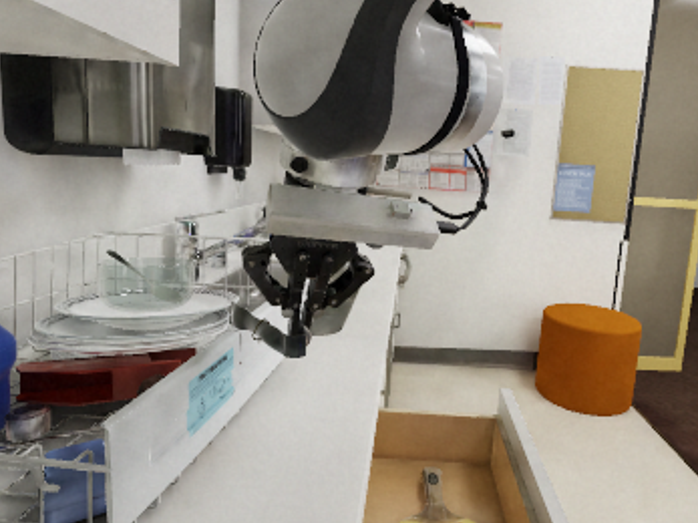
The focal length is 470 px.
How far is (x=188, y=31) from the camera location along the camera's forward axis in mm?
969

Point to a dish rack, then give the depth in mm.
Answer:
(157, 429), 470 mm

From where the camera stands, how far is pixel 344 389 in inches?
29.60

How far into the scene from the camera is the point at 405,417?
82.8cm

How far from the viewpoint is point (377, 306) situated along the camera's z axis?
3.877 ft

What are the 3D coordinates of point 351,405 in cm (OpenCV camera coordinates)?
(2.3, 20.5, 70.3)

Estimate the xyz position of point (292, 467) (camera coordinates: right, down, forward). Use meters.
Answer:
(-0.047, 0.232, 0.566)

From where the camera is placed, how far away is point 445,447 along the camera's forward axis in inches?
32.57

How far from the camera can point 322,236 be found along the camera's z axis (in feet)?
1.172

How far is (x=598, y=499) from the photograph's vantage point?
1.713m

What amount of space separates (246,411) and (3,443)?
267mm

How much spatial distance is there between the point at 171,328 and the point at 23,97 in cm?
45.0

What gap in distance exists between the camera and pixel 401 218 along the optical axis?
1.199 feet

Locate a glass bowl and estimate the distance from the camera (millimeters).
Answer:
(131, 282), 792 millimeters

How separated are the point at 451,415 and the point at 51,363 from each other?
1.959 feet
